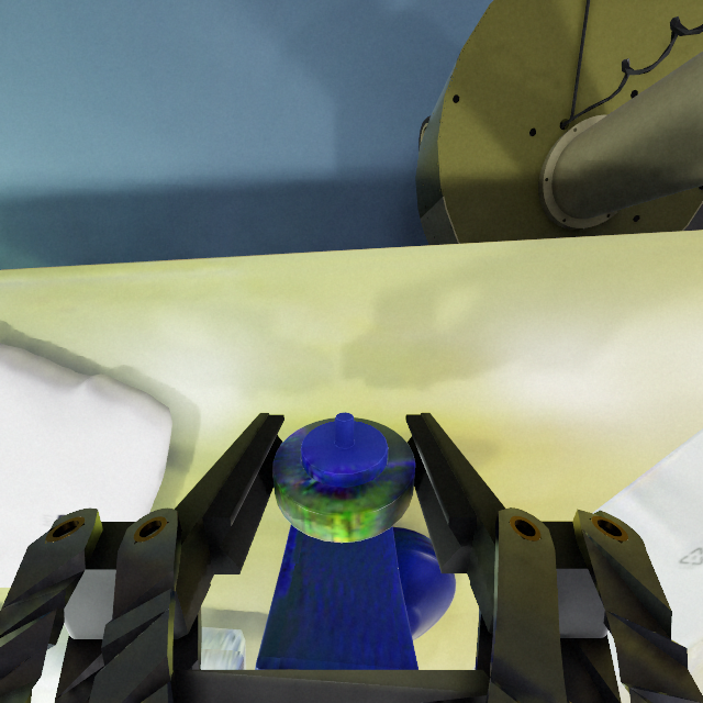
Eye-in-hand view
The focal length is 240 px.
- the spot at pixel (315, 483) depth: 8.7cm
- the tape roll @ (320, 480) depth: 8.8cm
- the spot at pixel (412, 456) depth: 10.2cm
